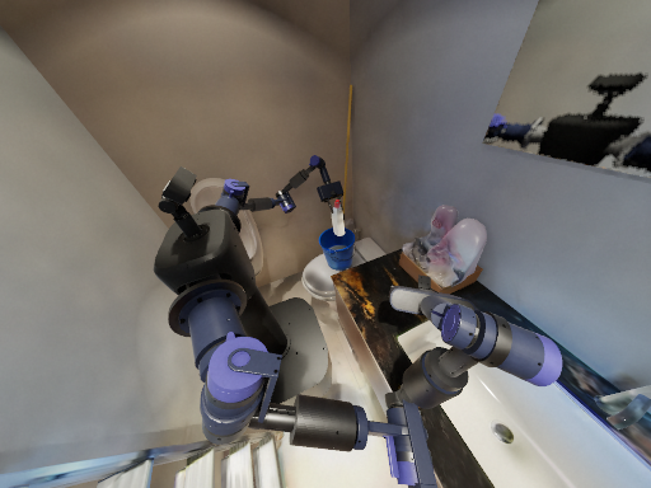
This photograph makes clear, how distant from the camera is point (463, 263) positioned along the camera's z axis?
726mm

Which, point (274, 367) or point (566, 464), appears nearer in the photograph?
point (274, 367)

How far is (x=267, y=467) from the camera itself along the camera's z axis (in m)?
0.92

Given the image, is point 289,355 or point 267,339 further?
point 289,355

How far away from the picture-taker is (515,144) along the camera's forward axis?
564mm

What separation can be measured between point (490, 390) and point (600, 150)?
2.495 feet

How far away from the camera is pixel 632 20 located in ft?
1.16

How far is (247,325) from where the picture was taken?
82.0 centimetres

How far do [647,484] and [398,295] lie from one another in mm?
732

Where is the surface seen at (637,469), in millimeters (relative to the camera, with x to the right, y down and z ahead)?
(739, 534, 446)

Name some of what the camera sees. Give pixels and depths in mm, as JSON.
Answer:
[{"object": "cardboard box", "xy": [468, 281], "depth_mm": 799}, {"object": "blue bucket", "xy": [340, 254], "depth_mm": 1311}]

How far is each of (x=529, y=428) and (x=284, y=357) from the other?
101.7cm

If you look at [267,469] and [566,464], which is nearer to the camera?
[566,464]

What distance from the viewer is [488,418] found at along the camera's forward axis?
615 millimetres

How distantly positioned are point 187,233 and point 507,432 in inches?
44.89

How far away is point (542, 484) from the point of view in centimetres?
51.2

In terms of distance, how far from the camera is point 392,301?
41.6 centimetres

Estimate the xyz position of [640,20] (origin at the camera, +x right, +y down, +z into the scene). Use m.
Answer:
(0.579, -0.410, 0.346)
